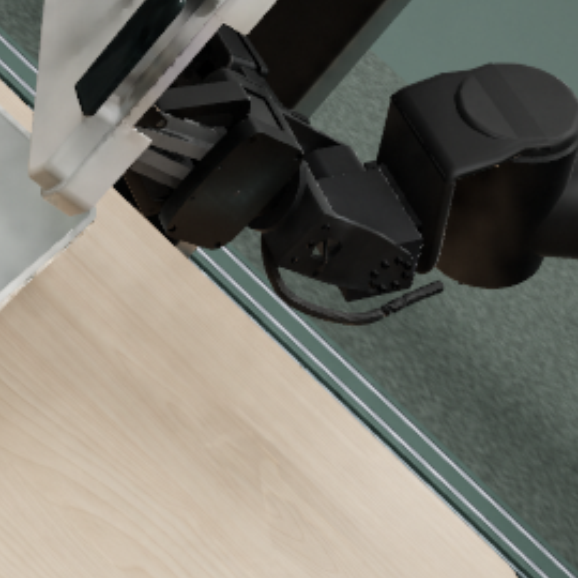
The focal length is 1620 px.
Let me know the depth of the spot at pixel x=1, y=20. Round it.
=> 2.3 meters
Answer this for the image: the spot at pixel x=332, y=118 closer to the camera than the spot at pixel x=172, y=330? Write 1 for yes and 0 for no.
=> 0
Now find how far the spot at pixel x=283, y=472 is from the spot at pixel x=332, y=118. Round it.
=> 1.5 meters
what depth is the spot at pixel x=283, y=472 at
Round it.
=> 1.1 meters
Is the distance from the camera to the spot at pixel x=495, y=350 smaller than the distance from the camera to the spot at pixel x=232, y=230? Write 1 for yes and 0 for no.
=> 0
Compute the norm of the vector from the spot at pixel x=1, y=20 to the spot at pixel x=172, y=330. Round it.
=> 1.3 meters
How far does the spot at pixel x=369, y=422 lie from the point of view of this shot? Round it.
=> 2.1 meters
